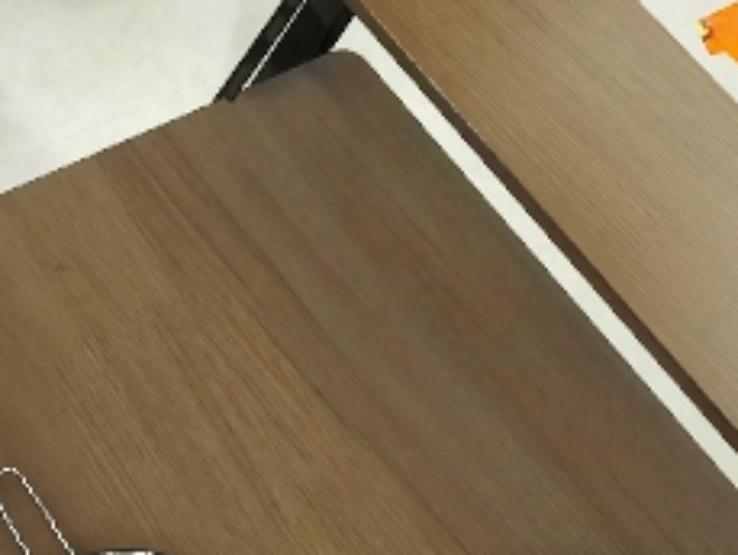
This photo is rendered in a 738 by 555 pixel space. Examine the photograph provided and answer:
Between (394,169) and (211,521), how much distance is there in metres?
0.279

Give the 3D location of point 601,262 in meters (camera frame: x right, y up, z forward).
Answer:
(0.125, 0.008, 1.202)

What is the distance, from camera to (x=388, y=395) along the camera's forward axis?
1298 mm

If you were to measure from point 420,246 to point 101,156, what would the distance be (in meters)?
0.206

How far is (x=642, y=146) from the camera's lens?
1.258 metres

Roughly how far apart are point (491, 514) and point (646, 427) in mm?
112

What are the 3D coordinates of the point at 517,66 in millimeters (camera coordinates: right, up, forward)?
(86, 122, 1287)

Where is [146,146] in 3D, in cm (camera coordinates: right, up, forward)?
(-13.8, 8.1, 139.8)

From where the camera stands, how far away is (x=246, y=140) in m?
1.407

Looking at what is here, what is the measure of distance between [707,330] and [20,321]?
0.403 metres

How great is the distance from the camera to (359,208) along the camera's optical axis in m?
1.381

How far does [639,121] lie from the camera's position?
1.270 m

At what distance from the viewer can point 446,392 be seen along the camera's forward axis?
4.272ft

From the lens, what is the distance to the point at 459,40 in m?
1.295

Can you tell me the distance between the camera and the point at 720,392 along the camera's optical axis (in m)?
1.156

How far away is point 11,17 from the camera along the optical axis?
7.888ft
